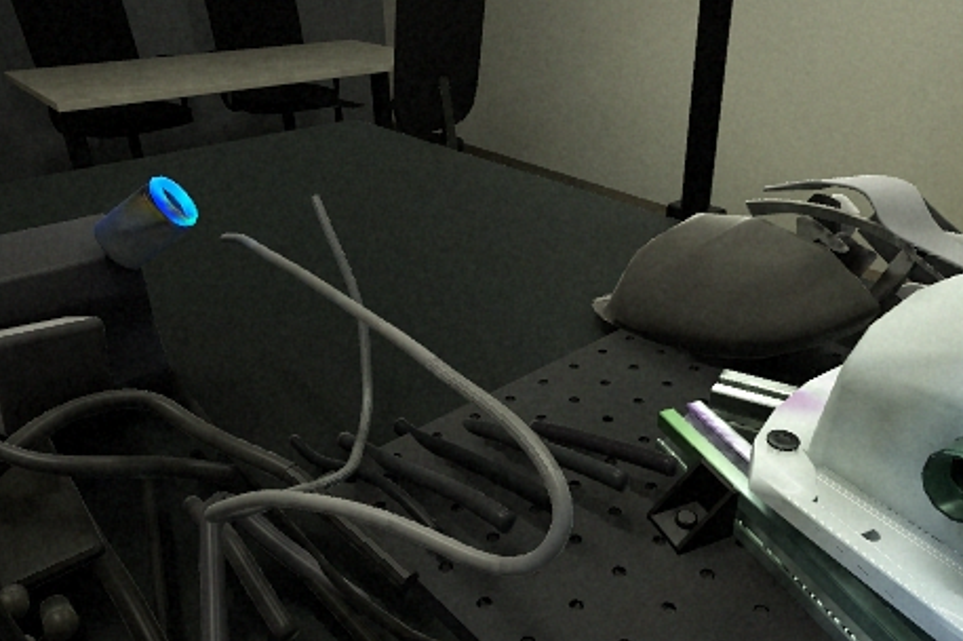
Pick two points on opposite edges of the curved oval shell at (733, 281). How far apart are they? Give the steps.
Physical span ≈ 22.4 cm
Edge pixels: (602, 316), (952, 224)
Apparent span = √((952 - 602)² + (316 - 224)²) = 362 px
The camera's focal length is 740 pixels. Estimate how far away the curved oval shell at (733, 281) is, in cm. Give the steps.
Depth = focal length × physical span / apparent span = 740 × 22.4 / 362 = 45.8 cm
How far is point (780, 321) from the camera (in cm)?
41.5
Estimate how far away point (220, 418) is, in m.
0.423
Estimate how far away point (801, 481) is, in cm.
27.5
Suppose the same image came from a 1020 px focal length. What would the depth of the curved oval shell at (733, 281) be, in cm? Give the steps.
Depth = focal length × physical span / apparent span = 1020 × 22.4 / 362 = 63.1 cm
